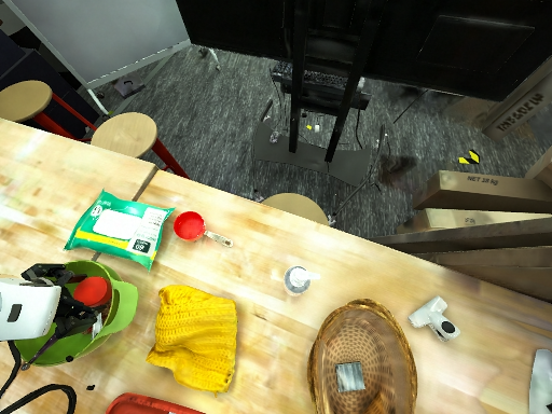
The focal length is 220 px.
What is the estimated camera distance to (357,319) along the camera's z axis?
0.444m

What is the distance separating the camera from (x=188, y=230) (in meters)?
0.555

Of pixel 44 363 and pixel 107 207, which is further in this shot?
pixel 107 207

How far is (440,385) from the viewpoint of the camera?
420mm

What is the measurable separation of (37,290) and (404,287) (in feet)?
2.135

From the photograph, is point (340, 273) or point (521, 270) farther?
point (340, 273)

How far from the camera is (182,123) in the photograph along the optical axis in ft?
6.587

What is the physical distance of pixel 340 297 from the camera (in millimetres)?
490

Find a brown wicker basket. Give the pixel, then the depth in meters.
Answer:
(391,376), 0.396 meters

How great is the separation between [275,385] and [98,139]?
52.74 inches

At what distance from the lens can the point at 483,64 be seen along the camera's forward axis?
0.796 m

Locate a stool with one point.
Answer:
(12,101)

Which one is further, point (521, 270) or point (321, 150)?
point (321, 150)

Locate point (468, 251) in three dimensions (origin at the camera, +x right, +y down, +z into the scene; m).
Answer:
(0.396, 0.092, 0.445)

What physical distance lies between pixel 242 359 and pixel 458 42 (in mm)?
1196

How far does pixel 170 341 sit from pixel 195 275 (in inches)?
5.61

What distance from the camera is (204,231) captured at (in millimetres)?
532

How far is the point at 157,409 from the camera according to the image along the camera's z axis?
1.375 ft

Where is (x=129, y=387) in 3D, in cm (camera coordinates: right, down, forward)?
(-29.5, 36.5, 43.7)
